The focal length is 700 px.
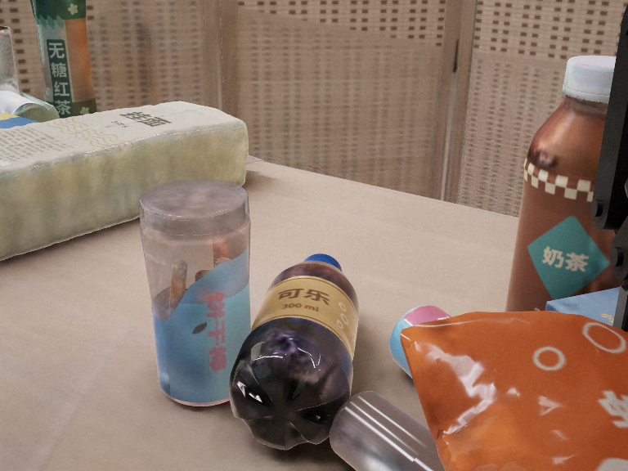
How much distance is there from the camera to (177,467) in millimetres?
337

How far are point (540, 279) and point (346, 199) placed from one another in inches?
12.67

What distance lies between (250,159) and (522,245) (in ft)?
1.27

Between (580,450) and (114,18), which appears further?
(114,18)

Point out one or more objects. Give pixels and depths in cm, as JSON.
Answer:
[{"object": "dark cola bottle", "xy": [284, 392], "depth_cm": 32.3}]

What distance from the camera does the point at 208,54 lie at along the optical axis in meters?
1.35

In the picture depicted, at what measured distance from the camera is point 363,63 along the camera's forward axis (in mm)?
1436

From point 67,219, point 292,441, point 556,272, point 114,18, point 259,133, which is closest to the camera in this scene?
point 292,441

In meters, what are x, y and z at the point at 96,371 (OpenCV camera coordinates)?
(-0.128, 0.080, 0.408)

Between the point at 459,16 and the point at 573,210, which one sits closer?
the point at 573,210

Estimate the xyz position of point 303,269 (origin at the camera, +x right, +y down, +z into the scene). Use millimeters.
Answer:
(-6, 20, 404)

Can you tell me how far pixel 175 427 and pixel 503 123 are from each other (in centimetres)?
122.8

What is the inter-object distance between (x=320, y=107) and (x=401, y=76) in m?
0.18

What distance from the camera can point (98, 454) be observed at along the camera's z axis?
34.5 cm

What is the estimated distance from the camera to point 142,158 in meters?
0.60

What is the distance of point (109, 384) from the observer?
397 millimetres

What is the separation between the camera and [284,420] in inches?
12.94

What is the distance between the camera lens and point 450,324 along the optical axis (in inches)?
6.88
